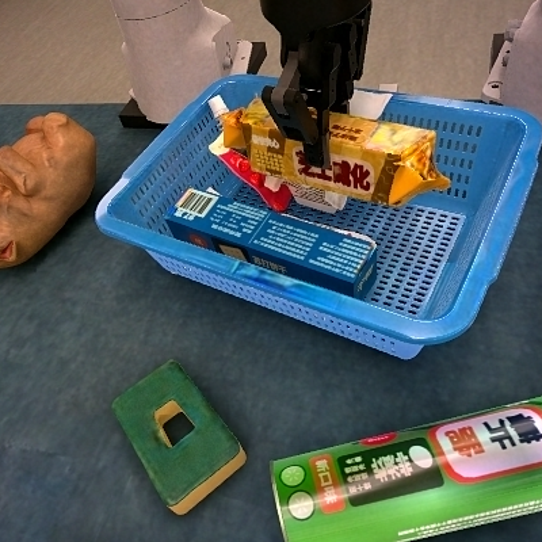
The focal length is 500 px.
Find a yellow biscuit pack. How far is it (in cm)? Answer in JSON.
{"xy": [394, 164], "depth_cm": 37.4}
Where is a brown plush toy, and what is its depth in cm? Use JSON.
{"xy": [49, 159], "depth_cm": 56.4}
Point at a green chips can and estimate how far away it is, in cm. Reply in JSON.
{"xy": [430, 460], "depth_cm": 31.3}
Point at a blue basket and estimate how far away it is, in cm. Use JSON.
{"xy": [515, 138], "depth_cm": 43.9}
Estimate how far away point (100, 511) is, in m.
0.40
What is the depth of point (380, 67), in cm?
205.7
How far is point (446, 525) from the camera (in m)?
0.31
